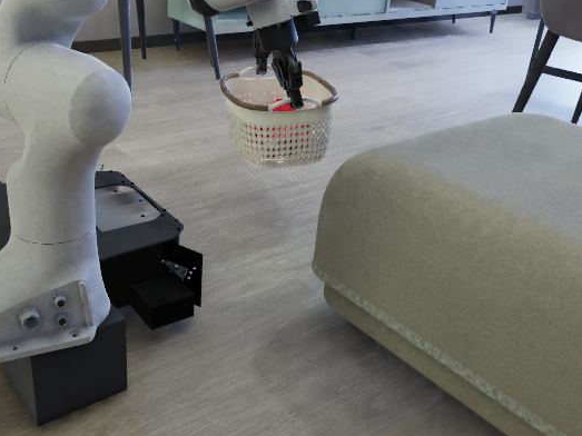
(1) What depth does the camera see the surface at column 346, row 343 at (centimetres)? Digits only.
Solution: 118.8
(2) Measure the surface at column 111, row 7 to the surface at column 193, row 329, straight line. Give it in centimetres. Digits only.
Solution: 197.0
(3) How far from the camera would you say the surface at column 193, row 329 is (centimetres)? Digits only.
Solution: 117.9
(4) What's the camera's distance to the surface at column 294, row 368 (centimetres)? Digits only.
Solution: 111.4
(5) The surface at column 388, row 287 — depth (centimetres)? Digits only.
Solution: 104.0
